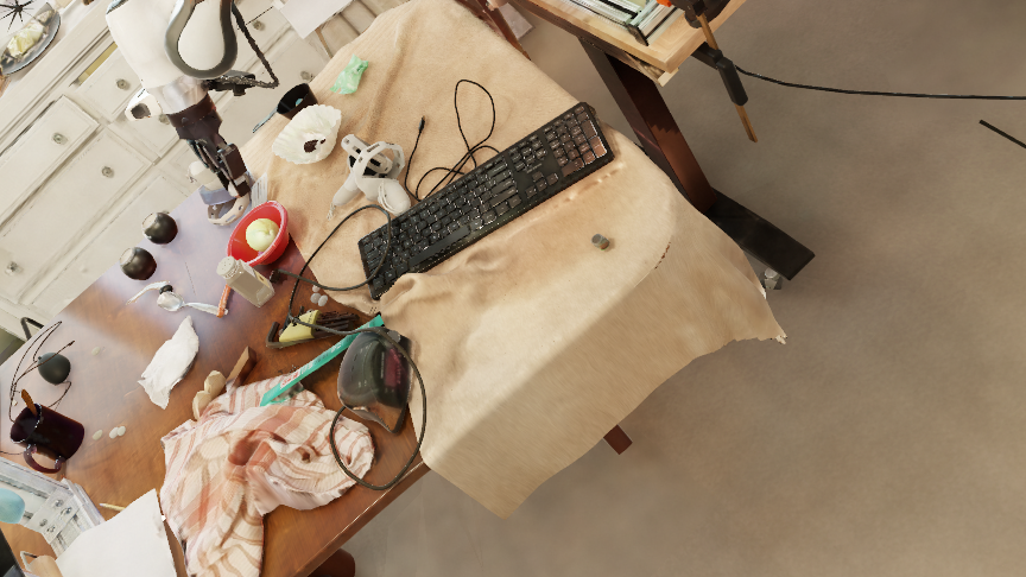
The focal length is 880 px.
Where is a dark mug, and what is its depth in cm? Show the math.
Pixel: (67, 436)
Opposite edges: (13, 424), (74, 454)
Size in pixels = √((74 − 13)² + (454 − 424)²) = 68 px
Physical size ≈ 12.1 cm
Distance = focal length × physical size / size in pixels = 880 × 12.1 / 68 = 156.6 cm
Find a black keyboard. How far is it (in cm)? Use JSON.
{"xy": [472, 221], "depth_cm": 140.8}
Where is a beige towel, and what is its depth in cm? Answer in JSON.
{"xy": [539, 293], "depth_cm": 127.4}
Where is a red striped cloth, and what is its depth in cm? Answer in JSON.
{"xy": [284, 452], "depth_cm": 130.3}
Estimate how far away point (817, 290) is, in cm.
192.7
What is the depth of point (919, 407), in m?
1.686
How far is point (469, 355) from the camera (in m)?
1.281
